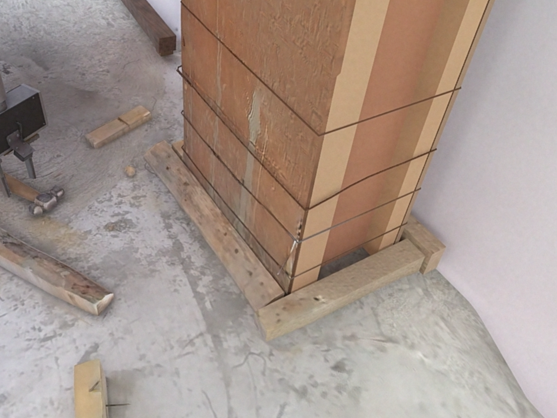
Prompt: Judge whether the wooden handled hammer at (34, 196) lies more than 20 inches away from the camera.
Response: Yes.

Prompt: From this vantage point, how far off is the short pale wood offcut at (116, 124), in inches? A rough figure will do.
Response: 50

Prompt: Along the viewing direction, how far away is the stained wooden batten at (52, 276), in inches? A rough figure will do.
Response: 37

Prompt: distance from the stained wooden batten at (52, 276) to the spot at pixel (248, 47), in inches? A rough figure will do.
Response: 20

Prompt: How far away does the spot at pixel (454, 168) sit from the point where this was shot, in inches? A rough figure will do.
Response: 40

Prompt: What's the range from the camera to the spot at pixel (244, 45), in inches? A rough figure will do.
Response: 31

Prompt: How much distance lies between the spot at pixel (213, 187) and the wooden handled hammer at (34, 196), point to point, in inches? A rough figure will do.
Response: 14

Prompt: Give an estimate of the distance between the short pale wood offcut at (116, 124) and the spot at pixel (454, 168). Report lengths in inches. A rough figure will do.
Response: 29

